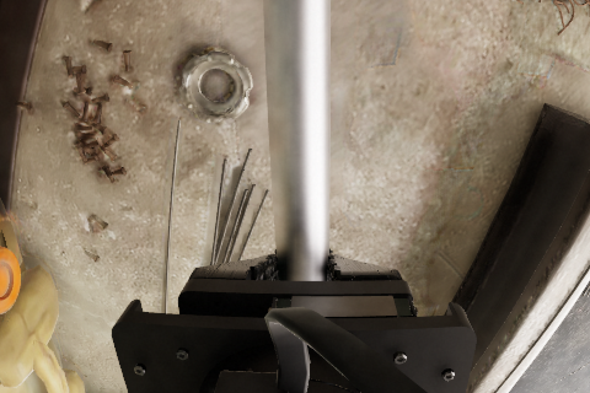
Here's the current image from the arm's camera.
**Question:** How wide must the gripper open to fit around the silver ring at (198, 68)? Give it in inches. Format: JSON
**Answer:** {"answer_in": 1.6}

